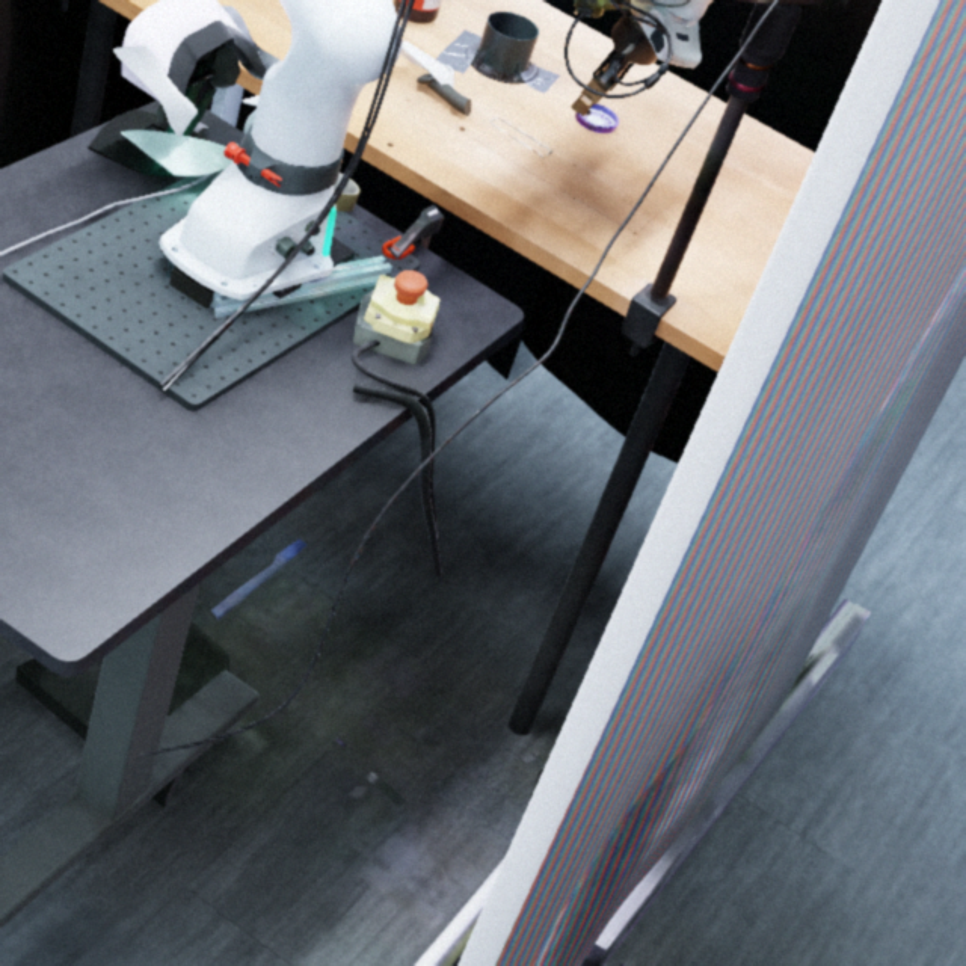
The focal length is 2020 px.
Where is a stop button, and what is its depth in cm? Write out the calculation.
Position in the image: (415, 308)
Edges: (385, 354), (413, 270)
Apparent size = sqrt((413 - 385)**2 + (354 - 270)**2) = 89 px
Real size ~ 10.7 cm
Distance = focal length * real size / apparent size = 2020 * 10.7 / 89 = 242.9 cm
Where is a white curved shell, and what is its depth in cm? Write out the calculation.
Position in the image: (172, 26)
Edges: (149, 155), (220, 6)
Apparent size = sqrt((220 - 149)**2 + (155 - 6)**2) = 165 px
Real size ~ 20.8 cm
Distance = focal length * real size / apparent size = 2020 * 20.8 / 165 = 254.6 cm
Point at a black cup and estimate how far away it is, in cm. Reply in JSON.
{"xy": [510, 62], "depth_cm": 299.8}
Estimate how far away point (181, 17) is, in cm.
249.4
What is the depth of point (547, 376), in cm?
395.4
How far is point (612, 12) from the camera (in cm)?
344.2
